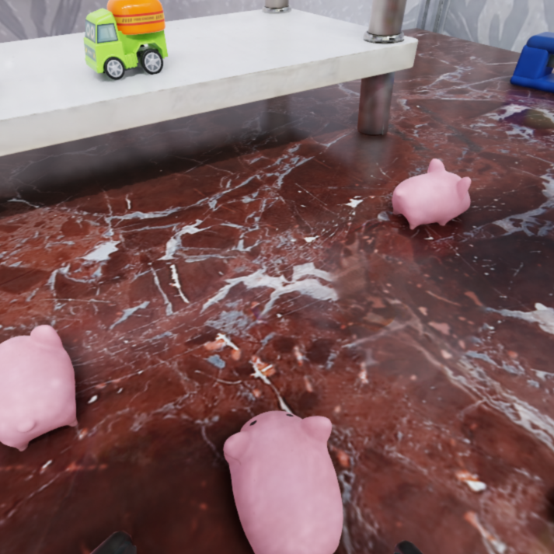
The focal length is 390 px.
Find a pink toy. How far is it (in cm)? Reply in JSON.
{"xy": [291, 527], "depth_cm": 9.6}
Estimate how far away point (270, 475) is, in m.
0.105
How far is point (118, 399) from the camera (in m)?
0.151
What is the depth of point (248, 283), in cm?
19.7
